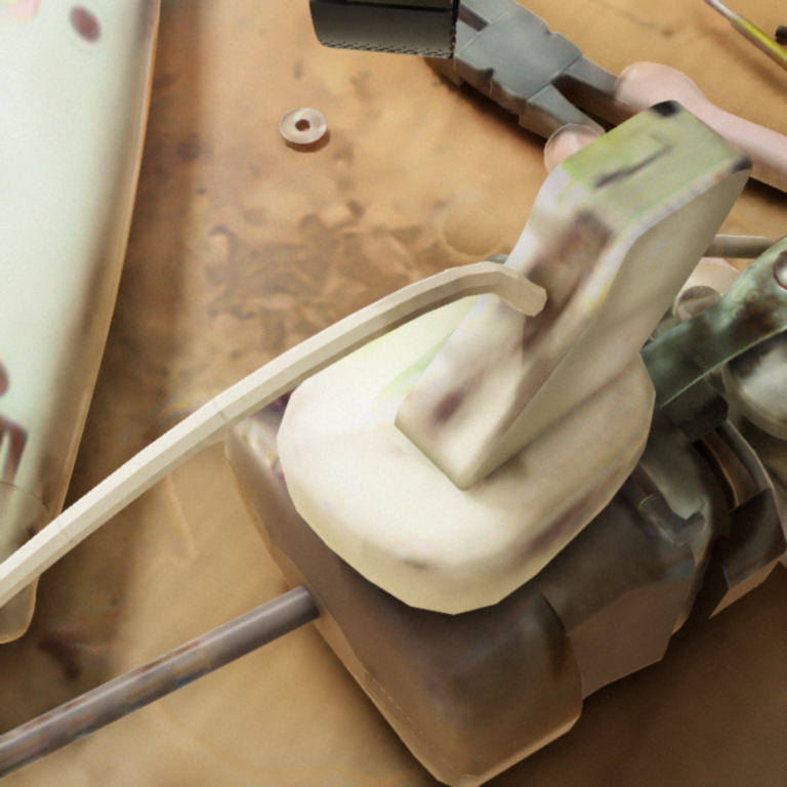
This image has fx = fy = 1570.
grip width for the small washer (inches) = 0.6
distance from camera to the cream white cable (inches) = 10.0
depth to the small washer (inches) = 17.9
